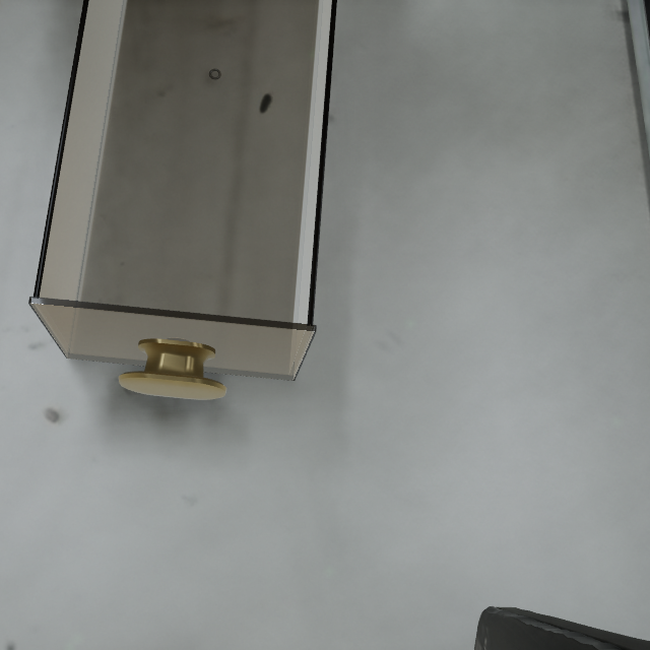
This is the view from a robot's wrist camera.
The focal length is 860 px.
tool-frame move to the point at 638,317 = Right 0.141 m; down 0.043 m; forward 0.159 m.
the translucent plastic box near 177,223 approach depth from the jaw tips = 0.175 m.
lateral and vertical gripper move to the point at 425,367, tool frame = Right 0.065 m; down 0.053 m.
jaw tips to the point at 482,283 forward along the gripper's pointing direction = 0.166 m.
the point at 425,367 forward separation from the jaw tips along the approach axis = 0.143 m.
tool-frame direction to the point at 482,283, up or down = Down.
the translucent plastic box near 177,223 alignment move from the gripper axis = Left 0.019 m; down 0.015 m.
